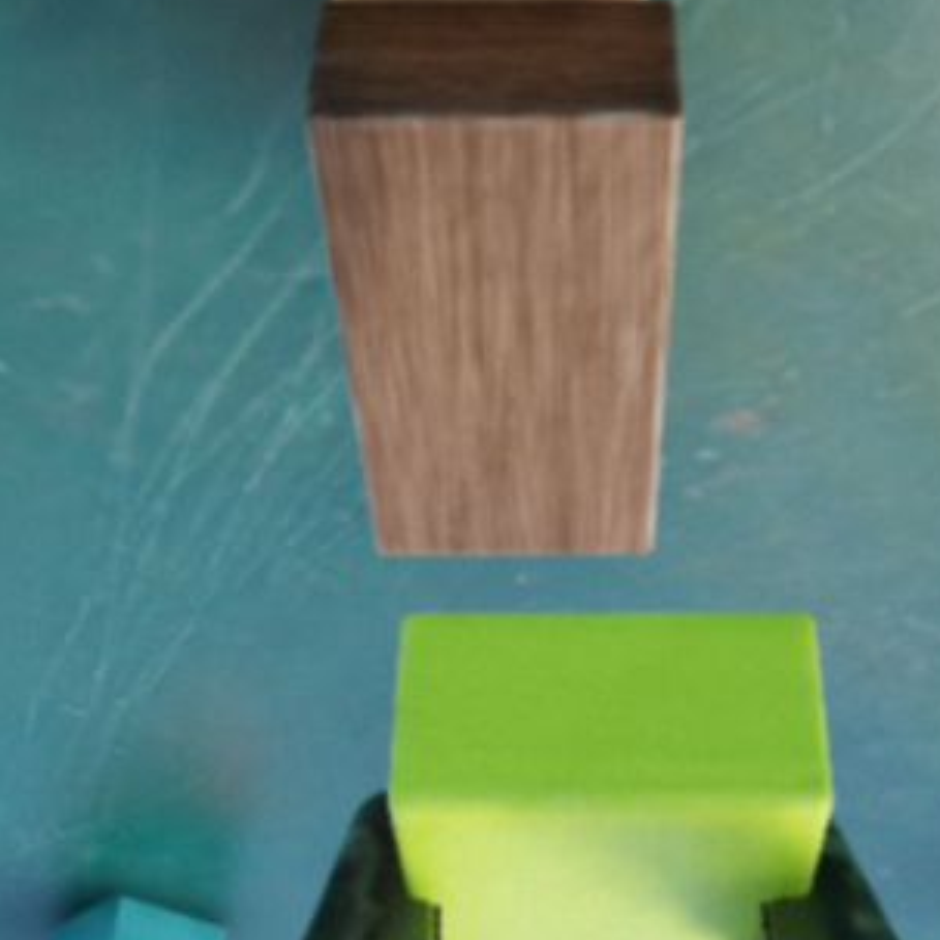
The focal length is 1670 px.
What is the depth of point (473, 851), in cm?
9.5
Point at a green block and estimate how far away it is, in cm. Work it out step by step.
Pixel: (622, 926)
Edges: (400, 850), (819, 850)
Apparent span = 819 - 400 = 419 px
Physical span ≈ 2.4 cm
Distance = focal length × physical span / apparent span = 1670 × 2.4 / 419 = 9.6 cm
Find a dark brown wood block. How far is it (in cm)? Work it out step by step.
Pixel: (470, 172)
Edges: (331, 277), (672, 277)
Apparent span = 672 - 331 = 341 px
Physical span ≈ 2.8 cm
Distance = focal length × physical span / apparent span = 1670 × 2.8 / 341 = 13.7 cm
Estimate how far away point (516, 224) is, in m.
0.132
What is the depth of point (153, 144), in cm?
20.3
